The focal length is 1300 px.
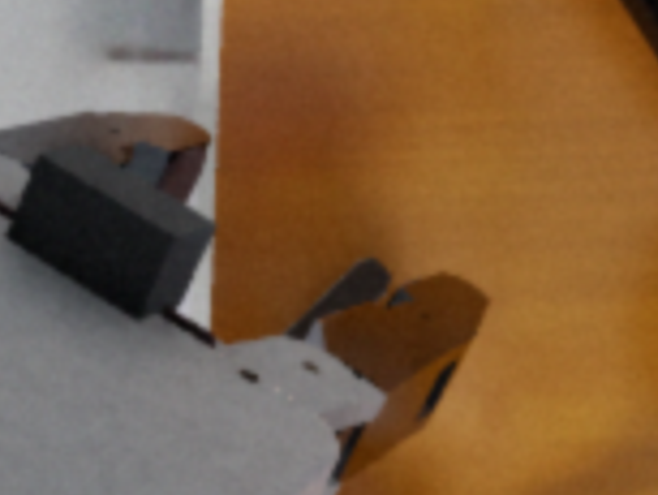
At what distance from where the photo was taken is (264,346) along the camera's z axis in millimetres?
328

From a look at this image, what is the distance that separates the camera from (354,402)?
322 mm

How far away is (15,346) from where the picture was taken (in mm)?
268

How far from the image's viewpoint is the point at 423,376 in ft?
1.22

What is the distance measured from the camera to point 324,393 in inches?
12.53

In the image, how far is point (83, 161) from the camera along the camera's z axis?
31.5 centimetres

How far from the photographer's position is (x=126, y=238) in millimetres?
302
